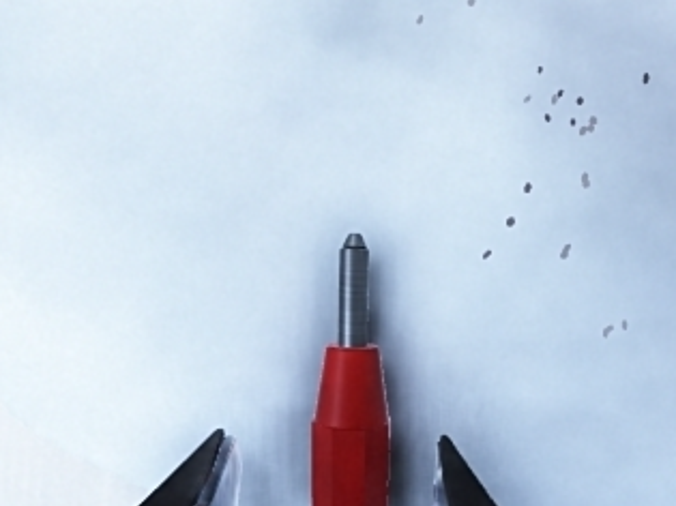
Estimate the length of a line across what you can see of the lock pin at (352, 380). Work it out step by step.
Real span ~ 1.1 cm
Edge pixels: (319, 380), (383, 380)
Span in pixels = 383 - 319 = 64 px
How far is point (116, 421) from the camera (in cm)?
11.0
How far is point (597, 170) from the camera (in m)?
0.109
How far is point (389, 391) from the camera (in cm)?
11.0
